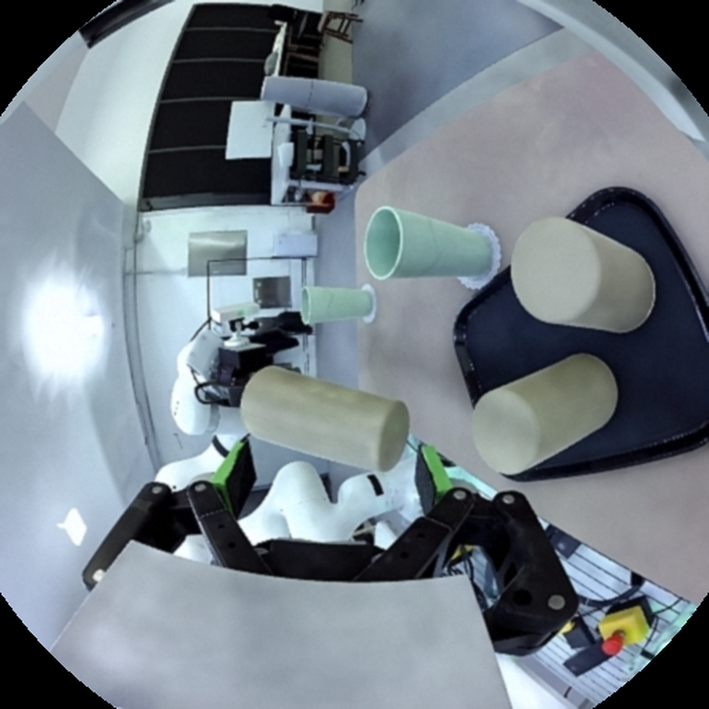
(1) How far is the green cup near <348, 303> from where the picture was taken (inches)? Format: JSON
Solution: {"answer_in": 26.3}
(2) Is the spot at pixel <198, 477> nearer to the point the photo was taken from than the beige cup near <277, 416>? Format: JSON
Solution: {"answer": true}
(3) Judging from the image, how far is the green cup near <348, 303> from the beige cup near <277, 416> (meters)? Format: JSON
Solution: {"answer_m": 0.439}
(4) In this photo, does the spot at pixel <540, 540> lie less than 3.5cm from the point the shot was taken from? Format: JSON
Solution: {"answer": false}
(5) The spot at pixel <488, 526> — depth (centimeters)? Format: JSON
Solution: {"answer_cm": 8.8}
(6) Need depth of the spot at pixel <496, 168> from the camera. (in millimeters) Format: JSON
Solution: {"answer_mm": 321}
